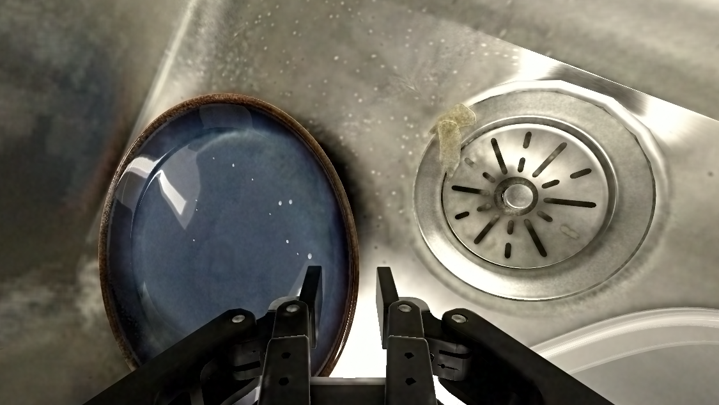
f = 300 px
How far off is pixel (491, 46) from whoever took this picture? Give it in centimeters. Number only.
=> 17.0
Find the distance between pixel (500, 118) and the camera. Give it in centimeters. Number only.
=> 17.5
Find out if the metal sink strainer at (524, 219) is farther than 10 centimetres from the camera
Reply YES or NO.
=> YES
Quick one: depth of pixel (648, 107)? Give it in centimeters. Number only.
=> 14.8
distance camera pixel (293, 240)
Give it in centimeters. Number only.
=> 19.3
